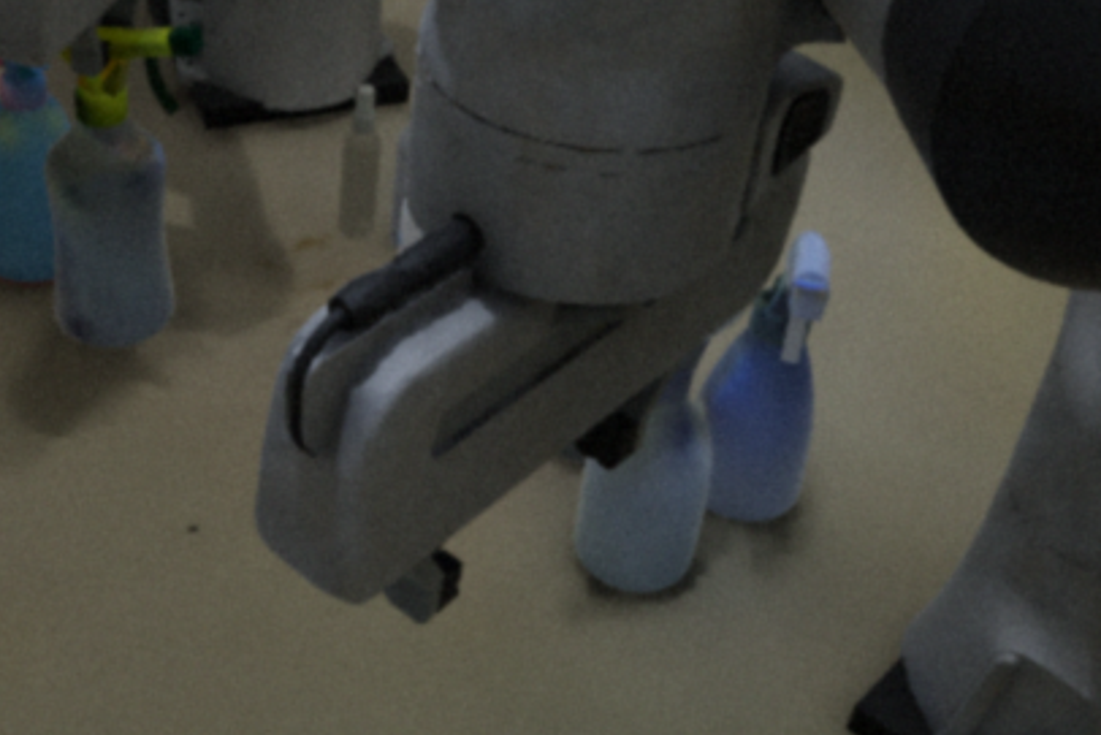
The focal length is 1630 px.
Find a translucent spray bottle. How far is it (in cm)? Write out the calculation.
Pixel: (120, 226)
Endpoints: (54, 236), (165, 229)
Size in pixels = sqrt((165 - 54)^2 + (236 - 229)^2) = 111 px
Real size: about 6.7 cm
Distance = focal length * real size / size in pixels = 1630 * 6.7 / 111 = 98.4 cm
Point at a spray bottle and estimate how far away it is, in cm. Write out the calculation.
Pixel: (619, 527)
Endpoints: (583, 482), (704, 502)
Size in pixels = sqrt((704 - 583)^2 + (502 - 482)^2) = 123 px
Real size: about 6.6 cm
Distance = focal length * real size / size in pixels = 1630 * 6.6 / 123 = 87.5 cm
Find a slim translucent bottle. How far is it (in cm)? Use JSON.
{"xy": [364, 193], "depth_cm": 116.0}
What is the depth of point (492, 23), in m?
0.377
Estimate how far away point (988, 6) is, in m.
0.296
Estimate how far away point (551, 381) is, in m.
0.439
